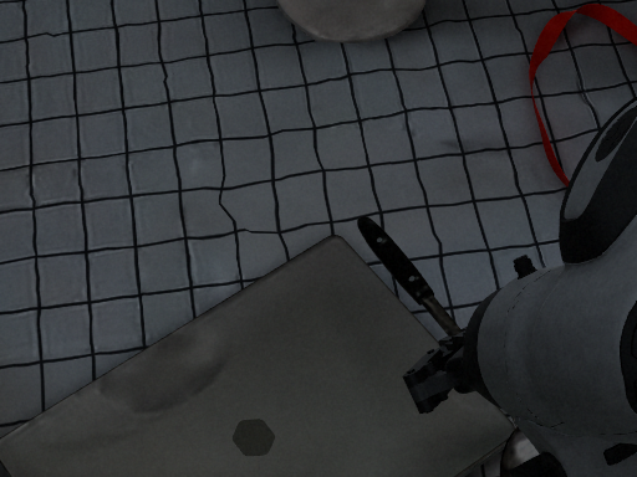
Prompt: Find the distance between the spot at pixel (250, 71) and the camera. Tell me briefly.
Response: 1.218 m or so.

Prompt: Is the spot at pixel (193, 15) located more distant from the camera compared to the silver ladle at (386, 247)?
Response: Yes

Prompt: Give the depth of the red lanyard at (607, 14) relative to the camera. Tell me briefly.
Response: About 1.231 m.

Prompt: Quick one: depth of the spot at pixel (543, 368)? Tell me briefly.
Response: 0.674 m from the camera.

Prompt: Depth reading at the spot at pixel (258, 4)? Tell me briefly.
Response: That's 1.265 m.

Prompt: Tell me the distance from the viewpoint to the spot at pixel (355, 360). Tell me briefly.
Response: Approximately 1.039 m.

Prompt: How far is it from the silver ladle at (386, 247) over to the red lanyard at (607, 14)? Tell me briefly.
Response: Somewhere around 0.360 m.

